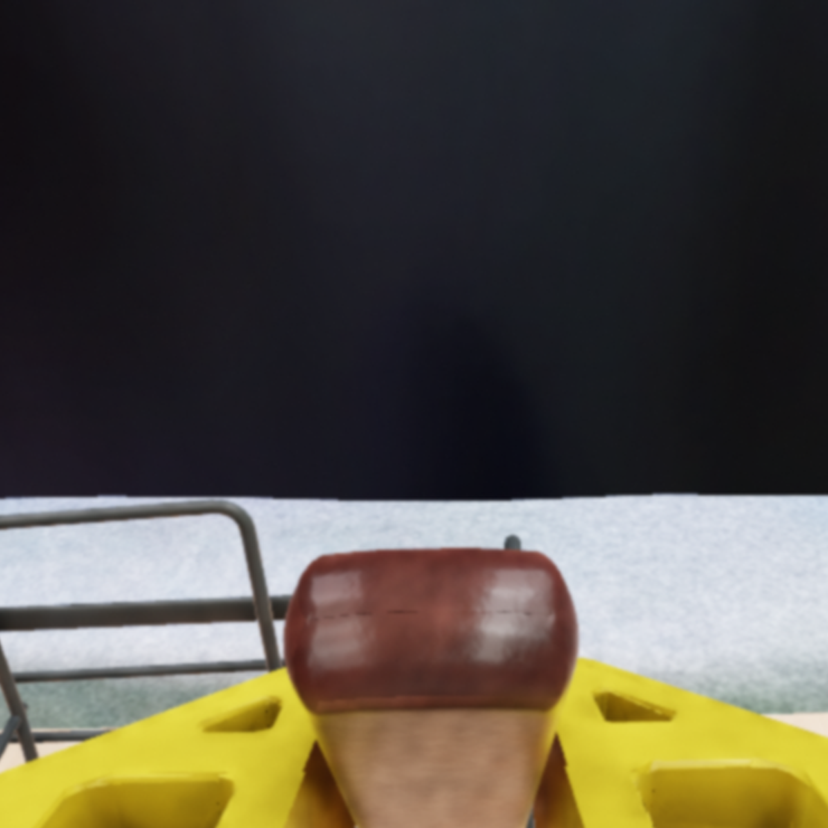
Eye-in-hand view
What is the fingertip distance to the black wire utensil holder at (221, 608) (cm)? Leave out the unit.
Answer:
12.1
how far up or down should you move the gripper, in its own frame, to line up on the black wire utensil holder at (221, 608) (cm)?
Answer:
6.6 down
